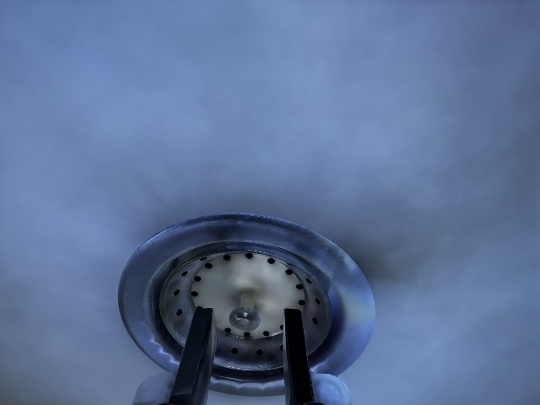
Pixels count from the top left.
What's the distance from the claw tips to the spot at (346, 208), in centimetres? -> Something like 6.1 centimetres.
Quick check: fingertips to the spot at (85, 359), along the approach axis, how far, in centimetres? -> About 1.3 centimetres.
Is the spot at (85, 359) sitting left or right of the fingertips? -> Should be left.
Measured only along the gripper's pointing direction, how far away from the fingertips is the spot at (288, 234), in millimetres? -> About 7 millimetres.
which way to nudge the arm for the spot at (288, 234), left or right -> Confirmed: right.
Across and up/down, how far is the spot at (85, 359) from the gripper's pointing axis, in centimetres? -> It's 8.4 centimetres to the left and 4.0 centimetres down in the gripper's frame.
